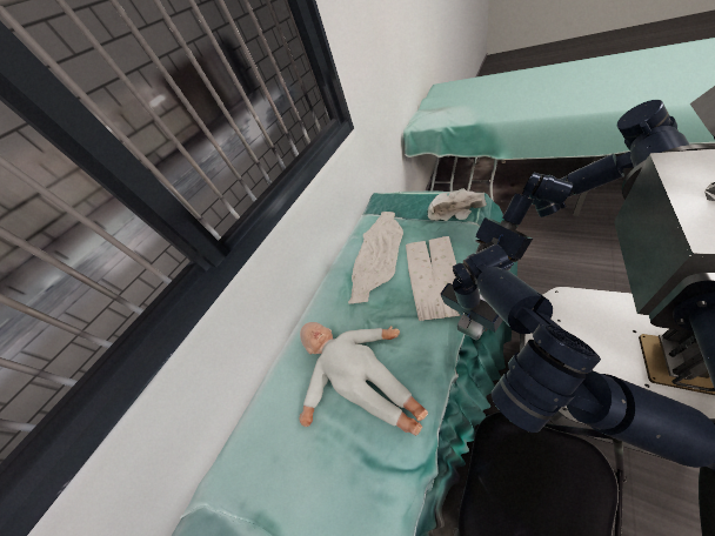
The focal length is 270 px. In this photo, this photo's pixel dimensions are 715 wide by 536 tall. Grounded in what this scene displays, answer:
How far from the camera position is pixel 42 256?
666 mm

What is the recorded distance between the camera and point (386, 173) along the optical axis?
1.710 metres

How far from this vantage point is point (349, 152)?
4.346 feet

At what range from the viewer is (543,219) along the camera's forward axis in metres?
1.884

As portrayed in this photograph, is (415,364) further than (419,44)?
No

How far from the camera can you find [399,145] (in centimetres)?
181.3

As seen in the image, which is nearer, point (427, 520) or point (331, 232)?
point (427, 520)

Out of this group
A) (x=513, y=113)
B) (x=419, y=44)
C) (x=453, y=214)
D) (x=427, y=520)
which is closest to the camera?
(x=427, y=520)

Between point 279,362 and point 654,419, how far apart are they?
101.0 cm

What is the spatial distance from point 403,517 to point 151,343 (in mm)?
784

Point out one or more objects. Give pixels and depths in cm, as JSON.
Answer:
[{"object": "baby doll", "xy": [346, 352], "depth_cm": 88.6}, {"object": "crumpled baby garment", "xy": [448, 205], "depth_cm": 122.6}]

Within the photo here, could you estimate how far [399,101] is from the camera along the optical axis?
1.711 m

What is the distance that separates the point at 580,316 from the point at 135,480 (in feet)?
5.062

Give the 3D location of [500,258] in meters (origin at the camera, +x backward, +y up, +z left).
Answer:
(-0.576, 0.022, -0.306)

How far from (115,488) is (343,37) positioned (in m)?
1.692

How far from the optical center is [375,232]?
4.347ft

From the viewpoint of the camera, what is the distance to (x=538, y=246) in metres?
1.767

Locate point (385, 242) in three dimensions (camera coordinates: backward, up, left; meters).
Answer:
(-1.268, 0.120, -0.131)
